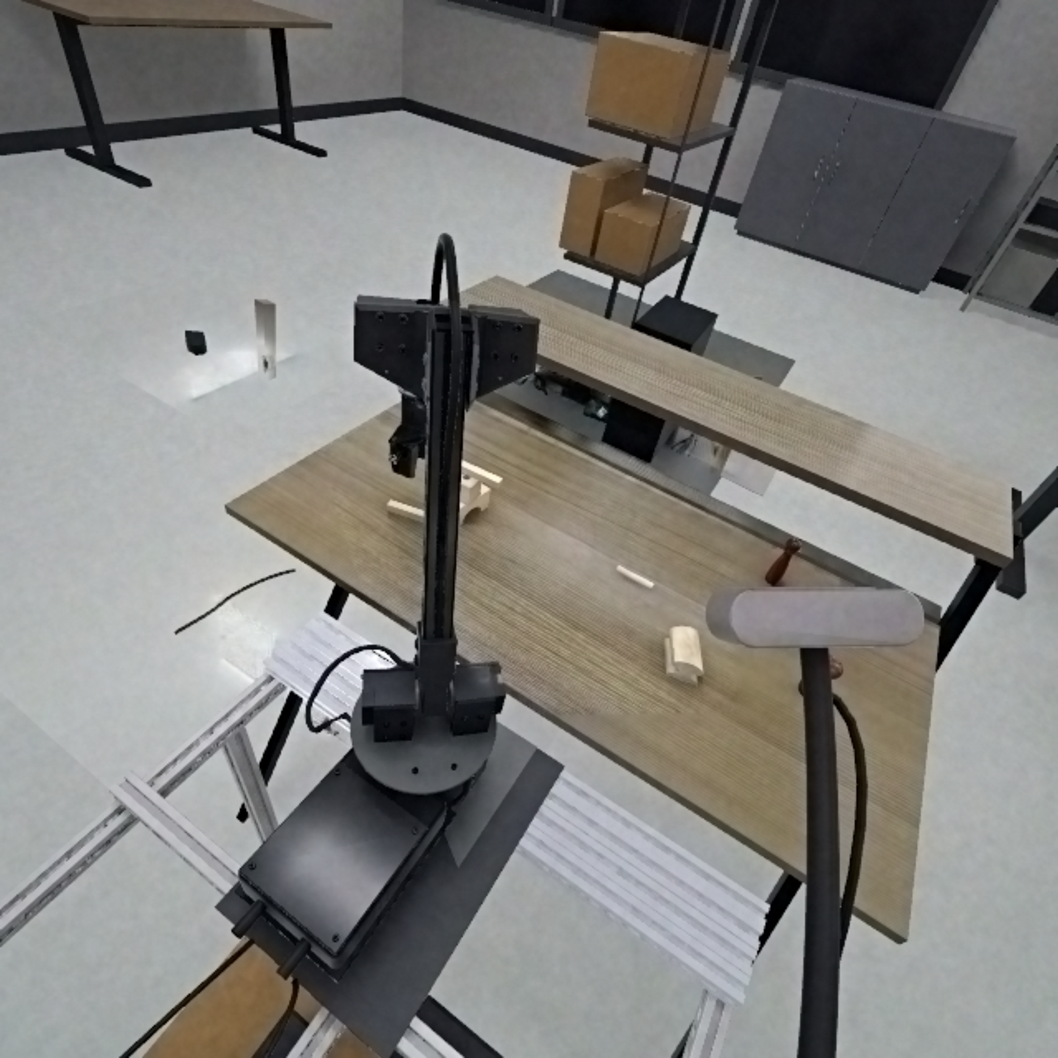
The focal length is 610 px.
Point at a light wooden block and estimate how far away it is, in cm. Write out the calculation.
Pixel: (688, 663)
Endpoints: (679, 626), (686, 682)
Size in the image = sqrt((686 - 679)^2 + (682 - 626)^2) = 56 px
Physical size: about 5.9 cm
Depth = focal length * physical size / size in the image = 610 * 5.9 / 56 = 64.3 cm
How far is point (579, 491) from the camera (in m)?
0.854
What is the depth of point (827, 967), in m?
0.217
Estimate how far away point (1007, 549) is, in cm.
68.0
